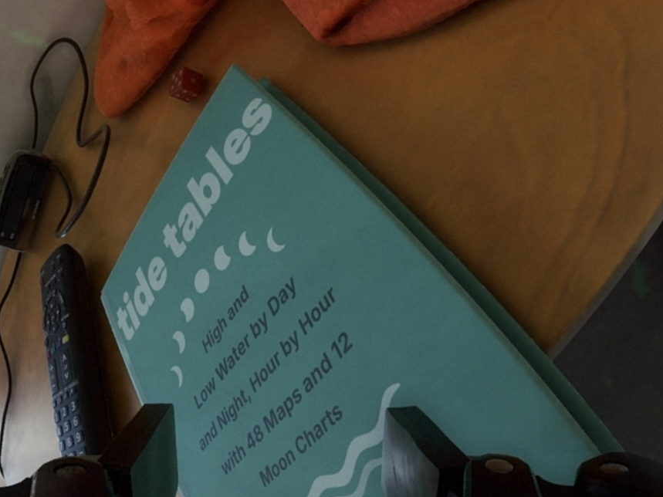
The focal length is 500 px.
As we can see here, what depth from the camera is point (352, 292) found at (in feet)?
0.535

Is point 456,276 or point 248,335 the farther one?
point 248,335

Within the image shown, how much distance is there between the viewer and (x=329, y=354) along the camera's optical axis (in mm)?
165

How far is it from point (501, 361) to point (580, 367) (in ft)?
0.832

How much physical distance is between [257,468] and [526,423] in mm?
104

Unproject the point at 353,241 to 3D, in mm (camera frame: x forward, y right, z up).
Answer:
(166, 7, 2)

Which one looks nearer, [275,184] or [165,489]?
[165,489]

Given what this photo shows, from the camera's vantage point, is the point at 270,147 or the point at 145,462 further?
the point at 270,147

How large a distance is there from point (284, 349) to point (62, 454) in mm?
220

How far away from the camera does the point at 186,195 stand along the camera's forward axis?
0.229 m

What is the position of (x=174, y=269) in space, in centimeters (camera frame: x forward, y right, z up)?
(22.6, -7.3, -1.0)

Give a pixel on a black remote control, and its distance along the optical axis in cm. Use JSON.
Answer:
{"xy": [76, 326], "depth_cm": 30.0}

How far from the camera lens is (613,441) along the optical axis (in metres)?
0.122

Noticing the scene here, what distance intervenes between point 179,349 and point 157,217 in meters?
0.071

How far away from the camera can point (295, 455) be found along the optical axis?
165mm

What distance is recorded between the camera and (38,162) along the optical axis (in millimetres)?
413

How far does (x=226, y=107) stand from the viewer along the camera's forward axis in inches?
8.68

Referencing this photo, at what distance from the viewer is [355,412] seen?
154 mm

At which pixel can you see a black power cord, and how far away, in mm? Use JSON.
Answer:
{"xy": [57, 236], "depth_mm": 321}
